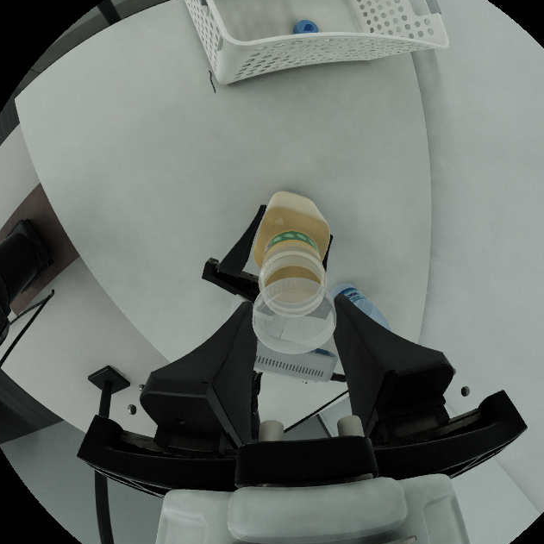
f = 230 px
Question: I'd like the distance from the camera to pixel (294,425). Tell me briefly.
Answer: The camera sees pixel (294,425) at a depth of 28.0 cm.

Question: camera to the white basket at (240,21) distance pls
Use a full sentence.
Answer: The image puts the white basket at (240,21) at a depth of 17.0 cm.

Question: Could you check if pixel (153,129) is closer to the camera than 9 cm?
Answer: no

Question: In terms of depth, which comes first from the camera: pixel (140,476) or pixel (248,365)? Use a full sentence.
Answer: Between pixel (140,476) and pixel (248,365), the one closer to the camera is pixel (140,476).

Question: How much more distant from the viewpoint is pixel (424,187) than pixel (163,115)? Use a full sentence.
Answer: Pixel (424,187) is farther from the camera than pixel (163,115) by 16.0 cm.

